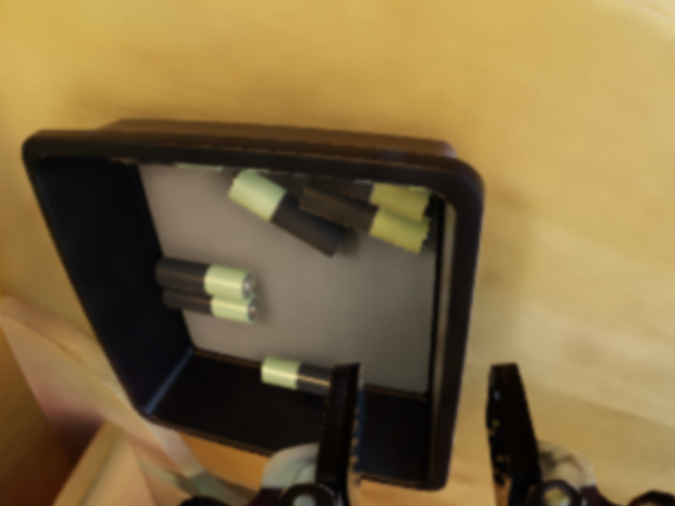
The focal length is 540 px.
At what distance from the camera does the battery at column 238, row 284 appear? Tell me briefly. -> Around 24.0 centimeters.
How far into the scene is the surface at column 585, row 401, counting from the camera? Tell me briefly. -> Close to 24.1 centimeters.
Tell me how far into the scene the surface at column 522, row 311 sits, measured from the camera. Tell me briefly. -> Close to 22.0 centimeters.
Report the point-to-point distance between the battery at column 238, row 284 and the surface at column 262, row 80. Tell me briefly. -> Just about 9.2 centimeters.
The surface at column 607, row 436 is how far from the camera? Tell me briefly. -> Roughly 25.3 centimeters from the viewpoint.
Which one is closer to the lens, the surface at column 306, row 262 or the surface at column 278, row 166, in this image? Answer in a sentence. -> The surface at column 278, row 166 is nearer the lens.
Which is the closer of the two, the surface at column 278, row 254 or the surface at column 262, row 80? Answer in a sentence. -> The closer one is the surface at column 262, row 80.
Measure how far the surface at column 278, row 166 and the surface at column 585, row 401 are from each other. Answer in a sentence. -> That's roughly 19.2 centimeters.
